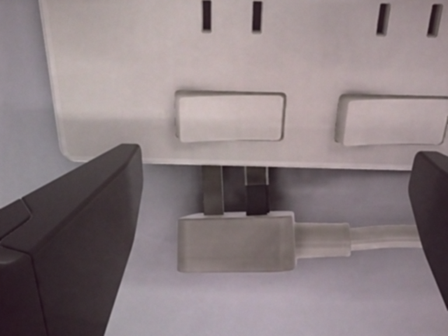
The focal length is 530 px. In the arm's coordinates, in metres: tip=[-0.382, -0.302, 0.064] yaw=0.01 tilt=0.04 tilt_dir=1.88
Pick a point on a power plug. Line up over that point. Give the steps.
Power plug: at (200, 245)
Going straight down, the gripper lands at: (270, 120)
Gap right in the picture ≈ -0.018 m
Gap up in the picture ≈ -0.037 m
Picture right, in the arm's axes = (cos(yaw), sin(yaw)) = (cos(0.01), sin(0.01)) = (1.000, 0.010)
Picture up, in the arm's axes = (-sin(yaw), cos(yaw)) = (-0.010, 1.000)
Move = gap right × picture right + gap up × picture up = -0.018 × (1.000, 0.010) + (-0.037) × (-0.010, 1.000) = (-0.018, -0.037) m
Target = tip + move = (-0.382, -0.302) + (-0.018, -0.037) = (-0.400, -0.339) m
Length of the move = √((-0.018)² + (-0.037)²) = 0.041 m
Already lined up (within 0.02 m)? 0.041 ≥ 0.02, so no
